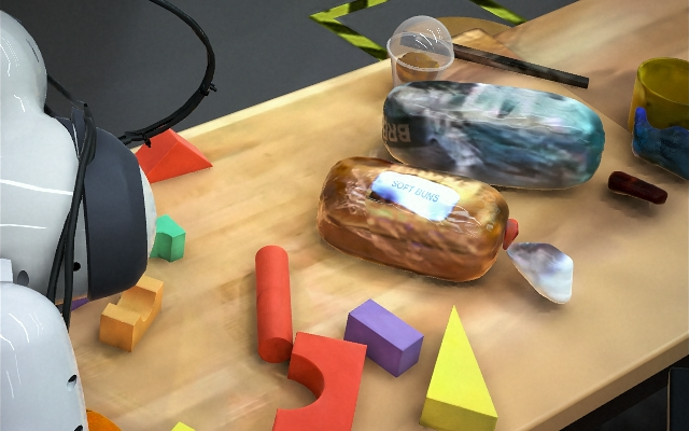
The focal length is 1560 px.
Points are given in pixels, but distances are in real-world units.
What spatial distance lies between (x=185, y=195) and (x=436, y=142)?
0.31 meters

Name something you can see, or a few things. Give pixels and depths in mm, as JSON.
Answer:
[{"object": "red arch block", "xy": [323, 377], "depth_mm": 1564}, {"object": "yellow wedge block", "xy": [455, 406], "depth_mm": 1558}, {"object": "orange arch block", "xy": [126, 318], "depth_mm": 1588}, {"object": "red cylinder", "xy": [279, 318], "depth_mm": 1623}, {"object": "wrapped loaf", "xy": [542, 141], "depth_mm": 1865}]

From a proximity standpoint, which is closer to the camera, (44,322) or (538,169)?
(44,322)

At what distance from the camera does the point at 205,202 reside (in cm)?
181.7

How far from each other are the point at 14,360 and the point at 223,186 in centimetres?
99.0

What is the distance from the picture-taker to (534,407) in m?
1.63

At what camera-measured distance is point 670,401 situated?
4.060 feet

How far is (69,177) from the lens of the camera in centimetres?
93.3

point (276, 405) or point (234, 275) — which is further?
point (234, 275)

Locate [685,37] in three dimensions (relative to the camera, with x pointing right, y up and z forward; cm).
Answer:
(49.7, 26.0, 228.2)

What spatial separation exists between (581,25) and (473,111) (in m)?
0.47

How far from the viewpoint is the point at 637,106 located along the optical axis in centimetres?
202.3

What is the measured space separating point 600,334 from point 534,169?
247mm

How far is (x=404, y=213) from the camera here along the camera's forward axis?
172.0cm

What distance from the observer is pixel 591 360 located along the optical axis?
1700 millimetres

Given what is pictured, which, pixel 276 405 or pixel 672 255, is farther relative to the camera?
pixel 672 255

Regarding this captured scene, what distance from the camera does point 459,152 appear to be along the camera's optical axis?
187.7 cm

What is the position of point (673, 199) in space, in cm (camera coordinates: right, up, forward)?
(41.1, 2.0, 195.8)
